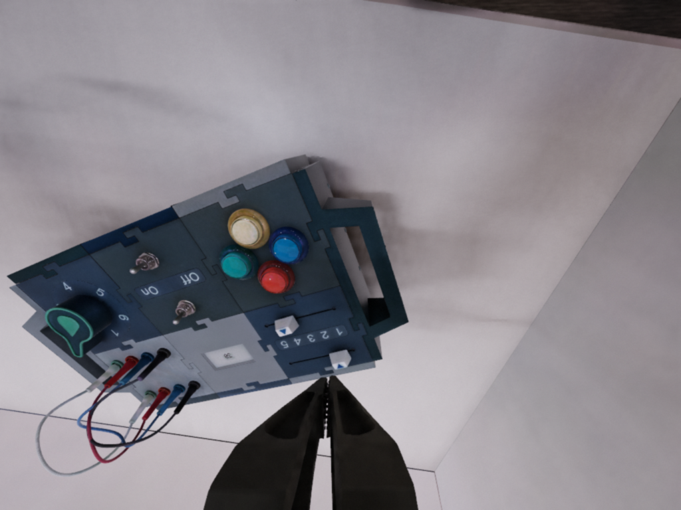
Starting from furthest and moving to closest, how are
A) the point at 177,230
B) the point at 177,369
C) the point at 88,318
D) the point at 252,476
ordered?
the point at 177,369 → the point at 88,318 → the point at 177,230 → the point at 252,476

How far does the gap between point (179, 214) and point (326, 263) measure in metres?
0.123

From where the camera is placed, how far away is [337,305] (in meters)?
0.215

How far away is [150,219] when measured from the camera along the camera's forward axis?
187 mm

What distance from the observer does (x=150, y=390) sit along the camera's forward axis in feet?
0.953

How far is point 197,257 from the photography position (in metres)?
0.200

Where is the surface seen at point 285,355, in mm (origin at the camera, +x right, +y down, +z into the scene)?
(-59, 108, 249)

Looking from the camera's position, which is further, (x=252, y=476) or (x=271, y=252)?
(x=271, y=252)

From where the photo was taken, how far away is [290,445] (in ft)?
0.243

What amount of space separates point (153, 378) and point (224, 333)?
0.131 meters

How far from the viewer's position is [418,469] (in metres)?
0.508

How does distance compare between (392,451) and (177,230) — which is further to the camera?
(177,230)

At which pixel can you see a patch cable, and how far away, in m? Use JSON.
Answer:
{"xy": [41, 423], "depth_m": 0.212}

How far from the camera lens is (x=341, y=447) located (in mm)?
73

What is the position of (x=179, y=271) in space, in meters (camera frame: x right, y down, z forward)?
(-0.144, 0.015, 0.208)

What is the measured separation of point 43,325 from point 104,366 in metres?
0.073

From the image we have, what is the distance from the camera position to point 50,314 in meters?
0.213

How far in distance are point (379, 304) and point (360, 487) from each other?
0.604ft
